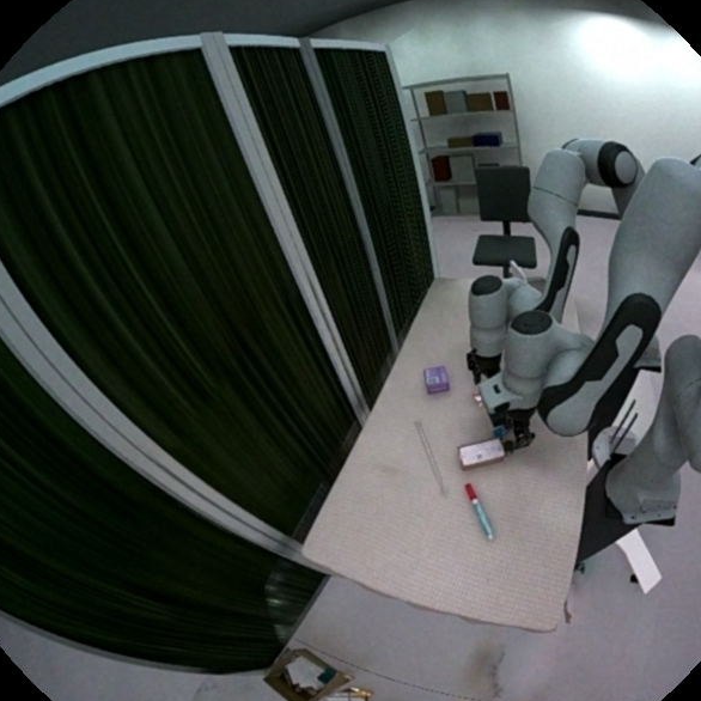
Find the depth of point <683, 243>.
approx. 7.3 inches
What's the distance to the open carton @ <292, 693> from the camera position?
approx. 28.4 inches
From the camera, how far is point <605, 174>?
approx. 16.0 inches
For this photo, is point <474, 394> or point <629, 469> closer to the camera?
point <629, 469>
